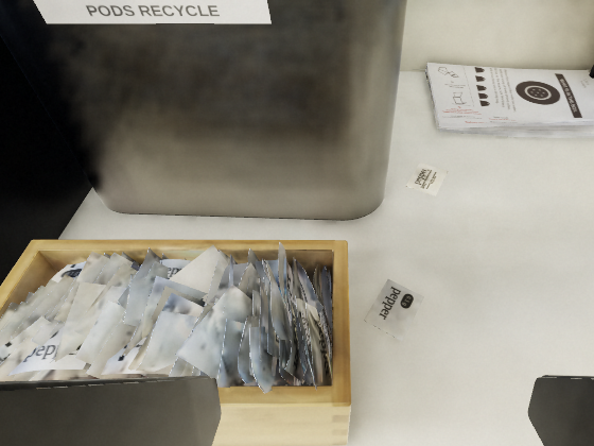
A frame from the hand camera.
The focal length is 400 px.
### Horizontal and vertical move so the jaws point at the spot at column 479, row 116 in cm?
13.6 cm right; 2.1 cm up.

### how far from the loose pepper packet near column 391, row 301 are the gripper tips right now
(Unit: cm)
17.5 cm.

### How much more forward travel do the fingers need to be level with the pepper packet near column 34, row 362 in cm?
6.9 cm.

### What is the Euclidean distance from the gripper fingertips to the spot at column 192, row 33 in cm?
20.5 cm.

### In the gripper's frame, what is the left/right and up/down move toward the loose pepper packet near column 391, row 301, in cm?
2.8 cm right; 7.5 cm down.

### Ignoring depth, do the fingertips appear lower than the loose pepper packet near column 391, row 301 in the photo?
Yes.

